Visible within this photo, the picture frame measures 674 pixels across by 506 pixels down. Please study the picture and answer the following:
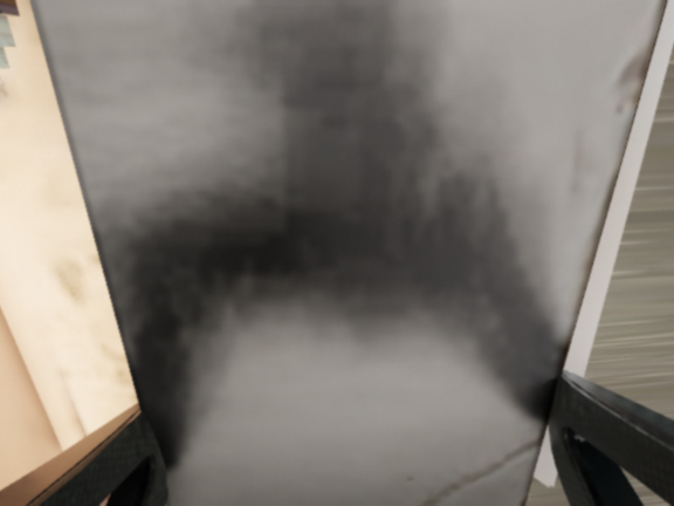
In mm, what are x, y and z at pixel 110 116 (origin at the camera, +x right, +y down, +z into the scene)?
(-35, -21, 64)

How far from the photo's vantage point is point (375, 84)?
0.065 m

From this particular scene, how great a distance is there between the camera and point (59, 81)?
62mm

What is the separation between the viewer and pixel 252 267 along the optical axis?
0.251 feet

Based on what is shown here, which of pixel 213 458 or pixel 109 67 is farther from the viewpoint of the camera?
pixel 213 458

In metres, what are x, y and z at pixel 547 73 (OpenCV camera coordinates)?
(0.033, -0.028, 0.065)

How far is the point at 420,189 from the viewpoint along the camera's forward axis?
72 millimetres

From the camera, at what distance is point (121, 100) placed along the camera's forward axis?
0.208 feet

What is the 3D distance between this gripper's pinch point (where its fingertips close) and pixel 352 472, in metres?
0.018

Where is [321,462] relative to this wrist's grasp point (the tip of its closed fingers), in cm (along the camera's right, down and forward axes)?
(-0.8, 1.3, 0.2)

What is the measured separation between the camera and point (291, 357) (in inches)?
3.37

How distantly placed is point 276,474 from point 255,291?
2.00 inches

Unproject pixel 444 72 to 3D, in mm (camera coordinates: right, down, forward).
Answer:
(17, -28, 64)

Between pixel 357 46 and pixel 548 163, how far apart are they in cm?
3.8

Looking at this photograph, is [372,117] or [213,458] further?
[213,458]

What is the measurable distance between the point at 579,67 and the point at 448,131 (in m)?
0.022

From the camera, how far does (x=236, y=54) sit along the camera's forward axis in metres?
0.062

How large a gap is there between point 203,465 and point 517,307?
79mm

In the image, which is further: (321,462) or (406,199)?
(321,462)

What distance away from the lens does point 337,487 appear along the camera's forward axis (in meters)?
0.103

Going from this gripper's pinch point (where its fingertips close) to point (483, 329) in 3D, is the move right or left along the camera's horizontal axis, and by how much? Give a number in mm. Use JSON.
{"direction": "right", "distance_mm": 26}

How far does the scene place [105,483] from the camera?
7.4 centimetres

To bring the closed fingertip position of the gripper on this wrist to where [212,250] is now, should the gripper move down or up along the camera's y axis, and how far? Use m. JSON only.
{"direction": "up", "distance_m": 0.037}

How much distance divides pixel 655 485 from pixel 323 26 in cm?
8.7

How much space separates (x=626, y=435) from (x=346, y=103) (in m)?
0.072
